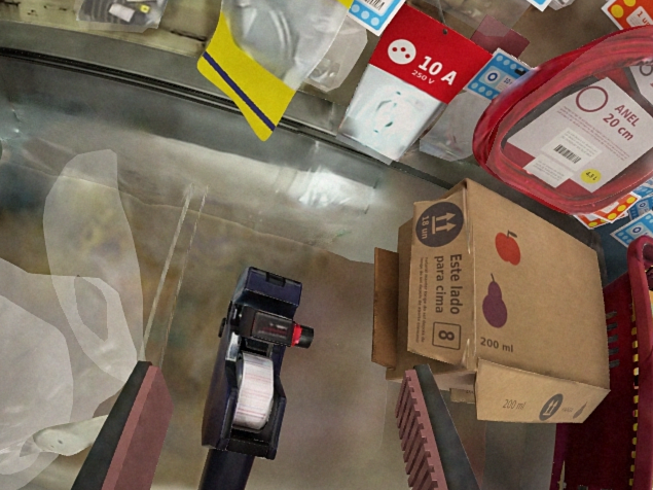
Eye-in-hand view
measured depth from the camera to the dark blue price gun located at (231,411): 206 millimeters
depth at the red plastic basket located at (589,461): 334 millimeters
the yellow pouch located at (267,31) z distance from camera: 235 millimeters
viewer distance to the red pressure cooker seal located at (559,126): 236 millimeters
